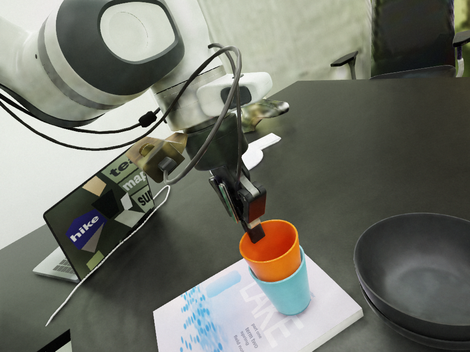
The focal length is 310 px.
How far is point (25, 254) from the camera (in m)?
0.964
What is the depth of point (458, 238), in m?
0.410
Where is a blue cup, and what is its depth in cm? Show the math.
Pixel: (297, 285)
Endpoints: (264, 293), (307, 275)
Size in pixels = √((307 − 264)² + (293 − 275)²) = 47 px
Actual size ≈ 6.3 cm
Depth = focal length × actual size / size in pixels = 310 × 6.3 / 47 = 41.6 cm
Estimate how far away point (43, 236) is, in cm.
102.9
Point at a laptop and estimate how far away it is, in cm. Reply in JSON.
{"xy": [89, 242], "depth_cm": 72.2}
